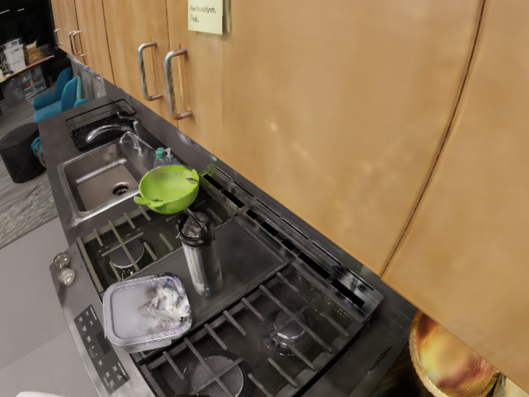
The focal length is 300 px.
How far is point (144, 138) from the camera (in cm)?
129.3
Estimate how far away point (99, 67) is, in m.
0.763
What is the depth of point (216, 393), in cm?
55.0
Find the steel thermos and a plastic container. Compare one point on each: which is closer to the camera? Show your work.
Steel thermos: at (202, 277), depth ≈ 64.2 cm
Plastic container: at (152, 329), depth ≈ 56.6 cm
Compare the depths: 56.6 < 64.2
Closer: plastic container
